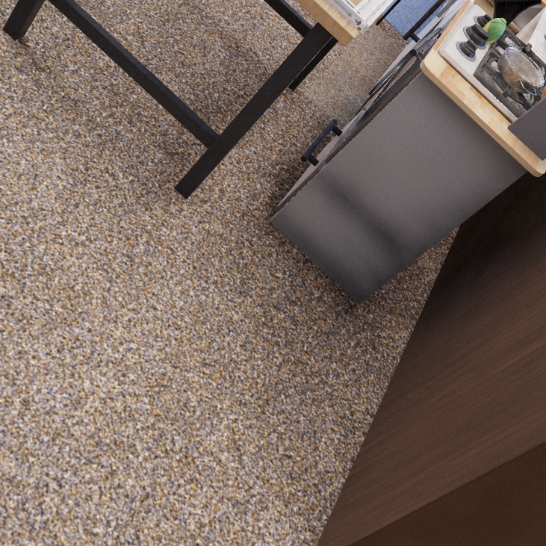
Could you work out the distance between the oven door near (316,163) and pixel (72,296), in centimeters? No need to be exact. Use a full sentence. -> The 3D distance between the oven door near (316,163) and pixel (72,296) comes to 65 cm.
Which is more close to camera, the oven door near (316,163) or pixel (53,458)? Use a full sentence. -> The oven door near (316,163) and pixel (53,458) differ in depth, and the closer of them is pixel (53,458).
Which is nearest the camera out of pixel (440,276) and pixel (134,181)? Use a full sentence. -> Looking at pixel (440,276) and pixel (134,181), the camera sits closer to pixel (134,181).
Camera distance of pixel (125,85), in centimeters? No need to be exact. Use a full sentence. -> Along the camera's viewing axis, pixel (125,85) is 191 cm out.
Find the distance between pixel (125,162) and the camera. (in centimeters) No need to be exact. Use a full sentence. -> Pixel (125,162) is at a depth of 179 cm.
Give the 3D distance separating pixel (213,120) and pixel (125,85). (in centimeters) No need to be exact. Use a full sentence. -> Pixel (125,85) lies at a distance from pixel (213,120) of about 22 cm.
